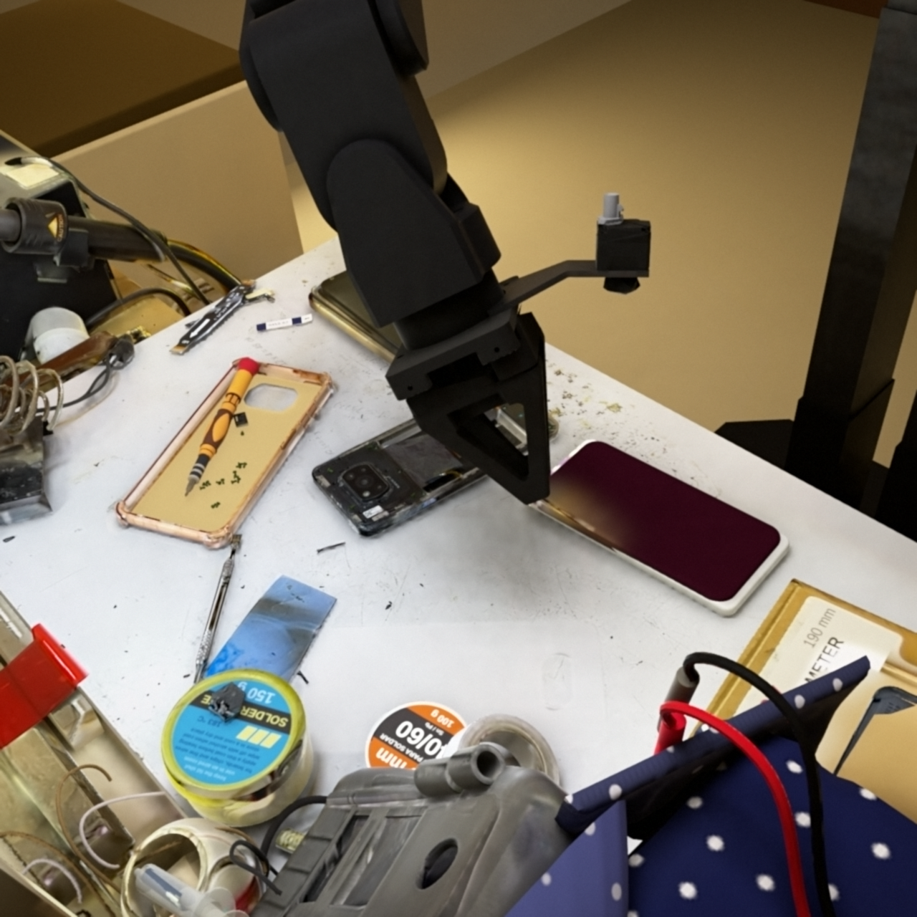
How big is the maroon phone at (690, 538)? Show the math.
Real size: about 15.3 cm
Endpoints: (558, 463), (762, 579)
Size in the image = sqrt((762 - 558)^2 + (579 - 463)^2) = 235 px
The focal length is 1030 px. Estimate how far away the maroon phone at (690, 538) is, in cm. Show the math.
Depth = focal length * real size / size in the image = 1030 * 15.3 / 235 = 67.1 cm
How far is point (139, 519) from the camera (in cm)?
68.4
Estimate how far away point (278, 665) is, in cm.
60.0
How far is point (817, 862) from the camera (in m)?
0.33
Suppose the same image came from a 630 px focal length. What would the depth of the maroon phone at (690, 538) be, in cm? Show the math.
Depth = focal length * real size / size in the image = 630 * 15.3 / 235 = 41.0 cm
